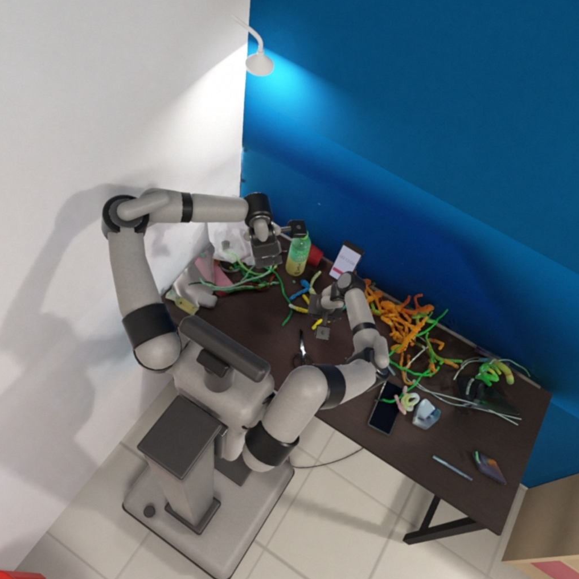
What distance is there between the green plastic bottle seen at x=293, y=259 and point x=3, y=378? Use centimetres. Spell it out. Eighty-nine centimetres
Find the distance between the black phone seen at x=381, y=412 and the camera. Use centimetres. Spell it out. One hundred fifty-six centimetres
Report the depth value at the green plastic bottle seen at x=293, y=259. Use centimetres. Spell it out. One hundred sixty-nine centimetres
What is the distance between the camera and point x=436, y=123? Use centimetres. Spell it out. One hundred twenty centimetres
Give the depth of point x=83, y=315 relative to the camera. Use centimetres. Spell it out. One hundred thirty-four centimetres
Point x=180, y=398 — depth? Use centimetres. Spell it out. One hundred three centimetres
